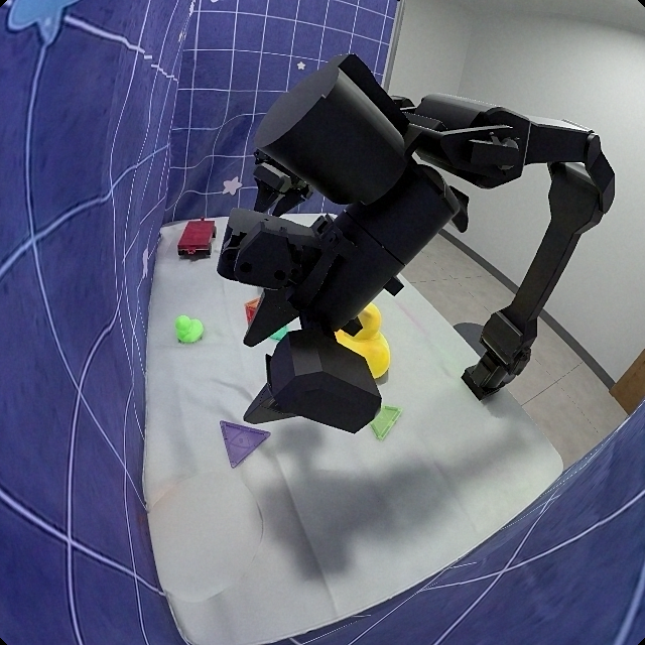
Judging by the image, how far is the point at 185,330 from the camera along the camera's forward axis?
1.599 feet

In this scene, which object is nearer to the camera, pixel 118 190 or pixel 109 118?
pixel 109 118

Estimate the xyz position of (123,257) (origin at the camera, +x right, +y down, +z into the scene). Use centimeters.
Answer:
(-23.9, -7.8, 31.5)

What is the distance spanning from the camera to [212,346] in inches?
19.85

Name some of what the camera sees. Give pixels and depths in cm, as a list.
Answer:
- purple triangle tile (239, 440): 37.7 cm
- red toy cart (201, 232): 73.3 cm
- lime green triangle tile (379, 430): 42.1 cm

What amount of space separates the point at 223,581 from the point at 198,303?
1.590ft

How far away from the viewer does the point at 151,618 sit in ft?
0.493

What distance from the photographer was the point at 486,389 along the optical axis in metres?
0.483

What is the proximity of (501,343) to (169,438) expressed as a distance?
493 millimetres

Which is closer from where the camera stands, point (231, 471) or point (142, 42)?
point (142, 42)

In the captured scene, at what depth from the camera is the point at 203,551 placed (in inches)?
10.32

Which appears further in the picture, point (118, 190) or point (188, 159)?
point (188, 159)

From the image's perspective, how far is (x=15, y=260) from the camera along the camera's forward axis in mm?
90

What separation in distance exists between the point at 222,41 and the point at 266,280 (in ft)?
2.693

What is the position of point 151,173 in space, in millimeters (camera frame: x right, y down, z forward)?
(-245, -213, 365)

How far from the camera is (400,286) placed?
0.660ft

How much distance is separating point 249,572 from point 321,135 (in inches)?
15.19

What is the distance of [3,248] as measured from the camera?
79 millimetres
